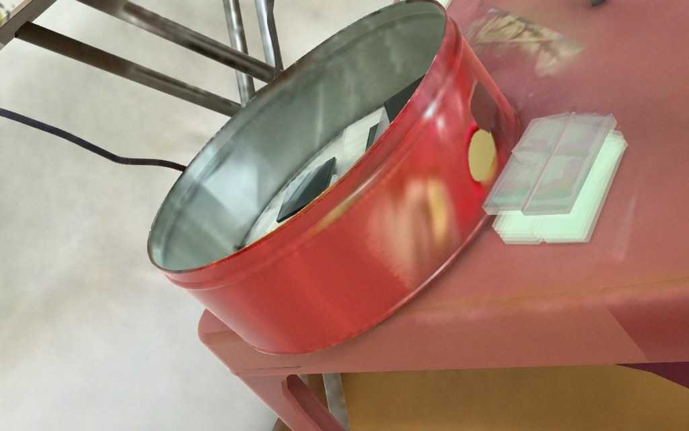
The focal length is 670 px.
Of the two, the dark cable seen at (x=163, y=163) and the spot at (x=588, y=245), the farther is the dark cable seen at (x=163, y=163).
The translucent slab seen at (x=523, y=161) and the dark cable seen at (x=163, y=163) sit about 32.6 centimetres from each other.
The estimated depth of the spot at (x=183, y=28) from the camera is 78.4 centimetres.
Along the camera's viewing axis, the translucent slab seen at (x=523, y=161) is 36.7 centimetres out.
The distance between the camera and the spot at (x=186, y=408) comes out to 111.3 centimetres.
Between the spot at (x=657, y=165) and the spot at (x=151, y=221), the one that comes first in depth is the spot at (x=657, y=165).
